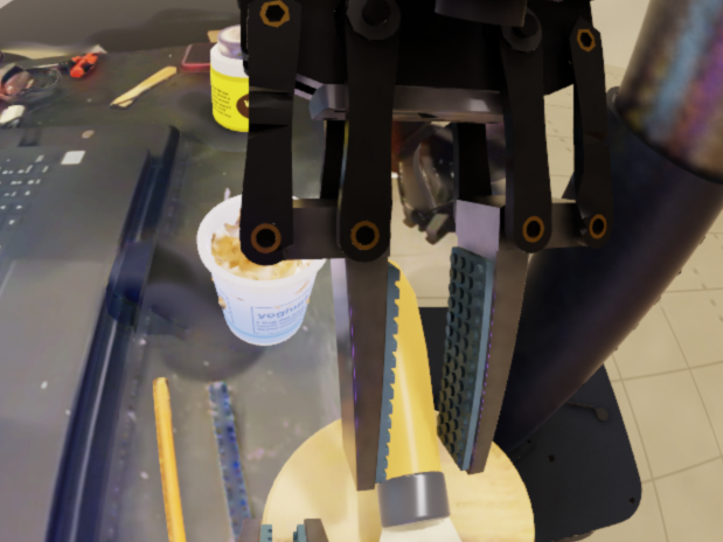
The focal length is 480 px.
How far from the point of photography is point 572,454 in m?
0.769

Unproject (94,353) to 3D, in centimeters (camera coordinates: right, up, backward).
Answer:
(-16.0, -5.4, -25.8)

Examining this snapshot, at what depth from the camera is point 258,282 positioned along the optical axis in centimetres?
24.0

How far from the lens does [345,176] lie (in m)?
0.095

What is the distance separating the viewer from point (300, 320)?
0.304 meters

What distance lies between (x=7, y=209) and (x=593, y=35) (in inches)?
15.75

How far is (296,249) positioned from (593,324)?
45.9 cm

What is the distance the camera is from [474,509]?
0.147 m

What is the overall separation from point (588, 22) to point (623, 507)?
87.8 centimetres

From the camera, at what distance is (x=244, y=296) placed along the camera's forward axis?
252mm

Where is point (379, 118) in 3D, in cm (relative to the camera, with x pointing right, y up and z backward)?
(0.4, 3.0, -9.4)

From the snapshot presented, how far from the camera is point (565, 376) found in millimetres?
546

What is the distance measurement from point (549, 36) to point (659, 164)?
311 mm

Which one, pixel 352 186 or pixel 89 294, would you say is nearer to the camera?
pixel 352 186

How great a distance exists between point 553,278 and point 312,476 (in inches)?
16.09

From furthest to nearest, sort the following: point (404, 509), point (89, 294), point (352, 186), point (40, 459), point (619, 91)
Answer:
point (619, 91) → point (89, 294) → point (40, 459) → point (404, 509) → point (352, 186)

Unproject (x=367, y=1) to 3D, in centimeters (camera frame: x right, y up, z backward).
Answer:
(0.3, 5.2, -8.4)

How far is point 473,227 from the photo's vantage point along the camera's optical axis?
0.405 feet

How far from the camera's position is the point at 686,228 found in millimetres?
363

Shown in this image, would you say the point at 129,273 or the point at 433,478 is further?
the point at 129,273

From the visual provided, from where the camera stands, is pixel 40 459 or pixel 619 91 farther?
pixel 619 91

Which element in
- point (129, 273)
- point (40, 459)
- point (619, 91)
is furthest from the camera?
point (619, 91)

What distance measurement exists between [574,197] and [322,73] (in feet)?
1.361
